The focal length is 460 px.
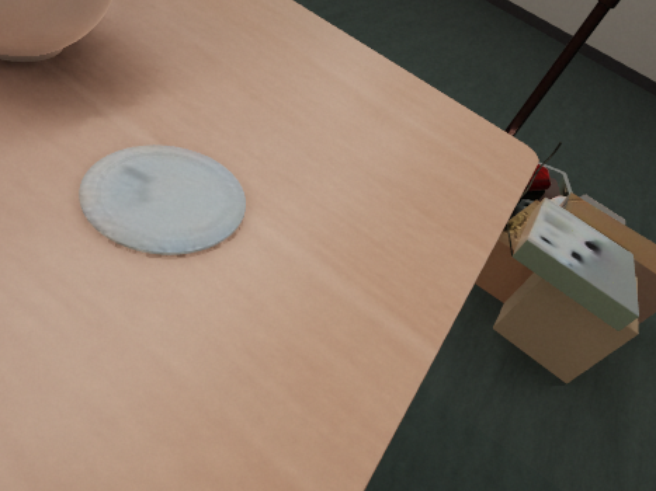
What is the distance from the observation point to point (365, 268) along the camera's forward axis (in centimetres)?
24.8

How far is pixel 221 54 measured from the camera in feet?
1.157

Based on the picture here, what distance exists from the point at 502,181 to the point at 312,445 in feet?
0.847

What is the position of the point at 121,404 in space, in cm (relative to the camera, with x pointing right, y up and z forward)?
(-7.3, -5.7, 16.9)

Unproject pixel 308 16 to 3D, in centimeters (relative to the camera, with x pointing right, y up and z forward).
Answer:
(-1.9, 22.8, 45.2)

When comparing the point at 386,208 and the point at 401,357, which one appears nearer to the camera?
the point at 401,357

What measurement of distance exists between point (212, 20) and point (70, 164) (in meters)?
0.212

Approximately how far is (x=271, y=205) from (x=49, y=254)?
0.107m

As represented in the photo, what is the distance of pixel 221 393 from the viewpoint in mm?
182

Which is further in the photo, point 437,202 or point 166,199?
point 437,202

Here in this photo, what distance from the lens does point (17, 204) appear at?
0.213 m

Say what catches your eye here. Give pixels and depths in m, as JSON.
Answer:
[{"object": "round disc", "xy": [198, 201], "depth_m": 0.242}]

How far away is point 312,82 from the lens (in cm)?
36.6

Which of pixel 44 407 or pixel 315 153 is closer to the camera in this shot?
pixel 44 407

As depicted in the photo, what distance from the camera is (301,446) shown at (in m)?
0.177

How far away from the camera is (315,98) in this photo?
0.350m

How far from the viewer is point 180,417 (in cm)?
17.2

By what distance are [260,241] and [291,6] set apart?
321mm
